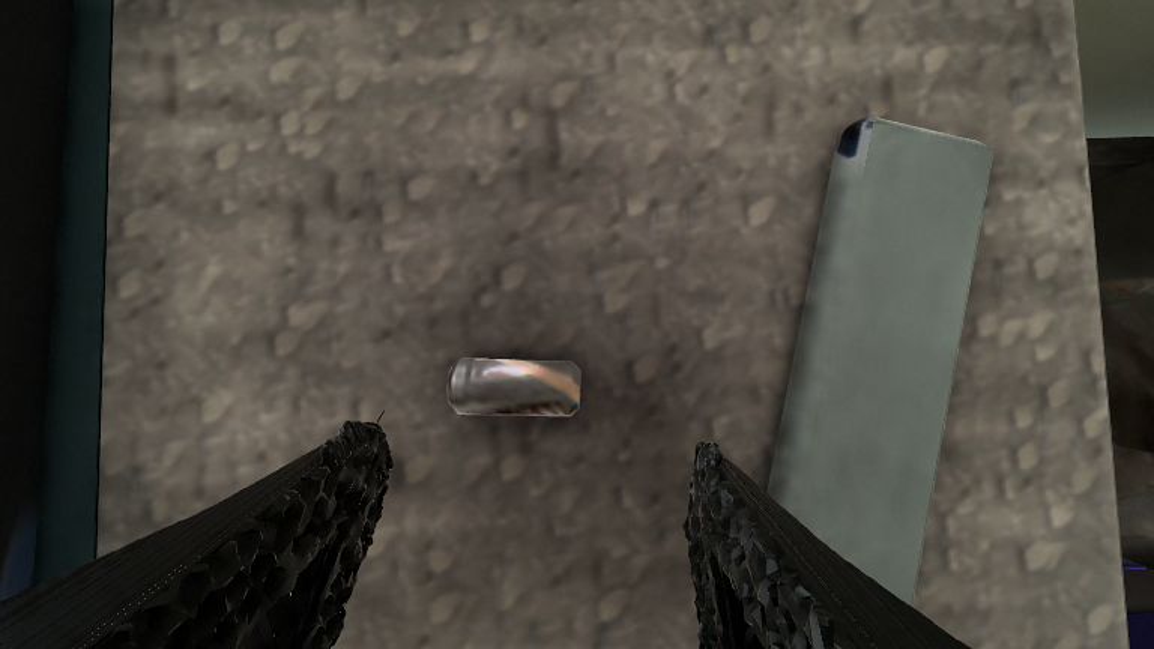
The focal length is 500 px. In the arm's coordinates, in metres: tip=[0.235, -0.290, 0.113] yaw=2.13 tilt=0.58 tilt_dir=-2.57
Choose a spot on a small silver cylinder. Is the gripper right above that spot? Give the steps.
Small silver cylinder: at (531, 382)
Spot straight below the gripper: (548, 421)
Error right in the image ~ -0.005 m
Error up in the image ~ 0.013 m
Image right, in the arm's axes = (cos(yaw), sin(yaw)) = (cos(2.13), sin(2.13)) = (-0.531, 0.848)
Image up, in the arm's axes = (-sin(yaw), cos(yaw)) = (-0.848, -0.531)
Move = error right * image right + error up * image up = -0.005 * (-0.531, 0.848) + 0.013 * (-0.848, -0.531) = (-0.008, -0.011) m
New position = tip + move = (0.235, -0.290) + (-0.008, -0.011) = (0.227, -0.301) m
Distance to move = sqrt((-0.008)**2 + (-0.011)**2) = 0.014 m
Lined up (within 0.02 m)? 0.014 < 0.02, so yes
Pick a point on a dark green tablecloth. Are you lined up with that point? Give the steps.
Dark green tablecloth: at (65, 538)
Spot straight below the gripper: (548, 421)
Error right in the image ~ -0.140 m
Error up in the image ~ -0.045 m
Image right, in the arm's axes = (cos(yaw), sin(yaw)) = (cos(2.13), sin(2.13)) = (-0.531, 0.848)
Image up, in the arm's axes = (-sin(yaw), cos(yaw)) = (-0.848, -0.531)
Move = error right * image right + error up * image up = -0.140 * (-0.531, 0.848) + (-0.045) * (-0.848, -0.531) = (0.113, -0.095) m
New position = tip + move = (0.235, -0.290) + (0.113, -0.095) = (0.348, -0.385) m
Distance to move = sqrt(0.113**2 + (-0.095)**2) = 0.148 m
Lined up (within 0.02 m)? 0.148 >= 0.02, so no
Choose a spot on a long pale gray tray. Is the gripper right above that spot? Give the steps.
Long pale gray tray: at (924, 214)
Spot straight below the gripper: (548, 421)
Error right in the image ~ 0.105 m
Error up in the image ~ 0.070 m
Image right, in the arm's axes = (cos(yaw), sin(yaw)) = (cos(2.13), sin(2.13)) = (-0.531, 0.848)
Image up, in the arm's axes = (-sin(yaw), cos(yaw)) = (-0.848, -0.531)
Move = error right * image right + error up * image up = 0.105 * (-0.531, 0.848) + 0.070 * (-0.848, -0.531) = (-0.115, 0.052) m
New position = tip + move = (0.235, -0.290) + (-0.115, 0.052) = (0.120, -0.238) m
Distance to move = sqrt((-0.115)**2 + 0.052**2) = 0.126 m
Lined up (within 0.02 m)? 0.126 >= 0.02, so no
